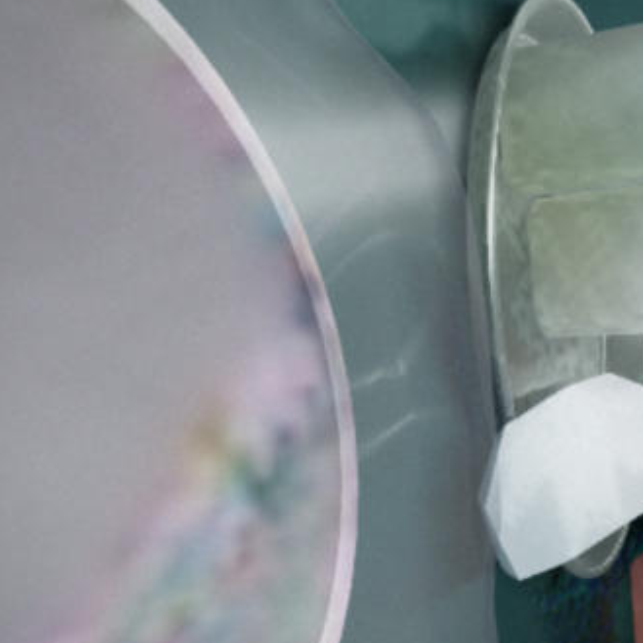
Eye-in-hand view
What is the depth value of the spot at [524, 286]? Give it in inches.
19.6 in.

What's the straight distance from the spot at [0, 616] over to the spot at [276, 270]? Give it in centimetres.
6.4 cm.

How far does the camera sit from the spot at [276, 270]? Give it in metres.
0.173 m.

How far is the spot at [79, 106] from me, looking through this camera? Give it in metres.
0.166 m.

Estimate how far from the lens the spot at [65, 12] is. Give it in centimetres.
15.5 cm.

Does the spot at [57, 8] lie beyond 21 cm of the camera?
No.

